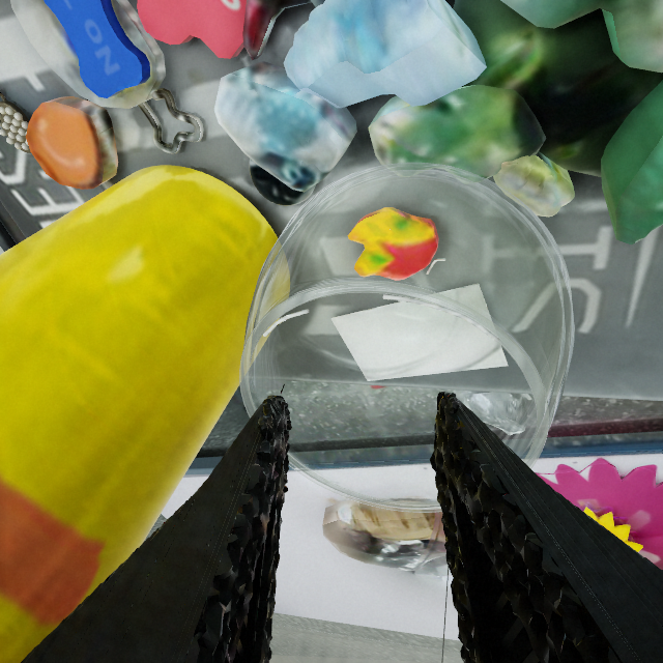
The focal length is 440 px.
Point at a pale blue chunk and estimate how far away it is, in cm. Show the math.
Pixel: (289, 152)
Opposite edges: (220, 79), (337, 161)
Apparent size = sqrt((337 - 220)^2 + (161 - 79)^2) = 143 px
True size ≈ 3.7 cm
Distance from the camera = focal length * true size / apparent size = 440 * 3.7 / 143 = 11.4 cm
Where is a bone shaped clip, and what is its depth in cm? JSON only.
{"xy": [149, 113], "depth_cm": 15.0}
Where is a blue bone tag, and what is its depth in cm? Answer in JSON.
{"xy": [111, 47], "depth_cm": 13.3}
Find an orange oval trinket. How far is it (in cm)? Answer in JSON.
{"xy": [85, 143], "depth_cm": 15.8}
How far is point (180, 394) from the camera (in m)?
0.116
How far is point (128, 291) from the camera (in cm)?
11.3
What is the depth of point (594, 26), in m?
0.089
